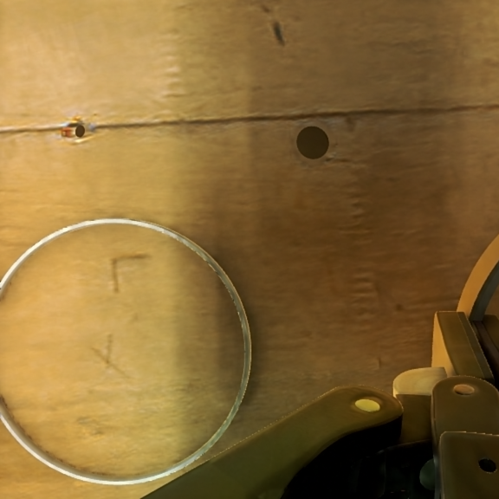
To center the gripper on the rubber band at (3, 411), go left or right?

left

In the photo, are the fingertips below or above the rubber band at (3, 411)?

above

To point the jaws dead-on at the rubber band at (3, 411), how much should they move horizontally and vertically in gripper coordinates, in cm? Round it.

13 to the left, then 3 down

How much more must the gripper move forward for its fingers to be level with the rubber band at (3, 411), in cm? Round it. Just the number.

3

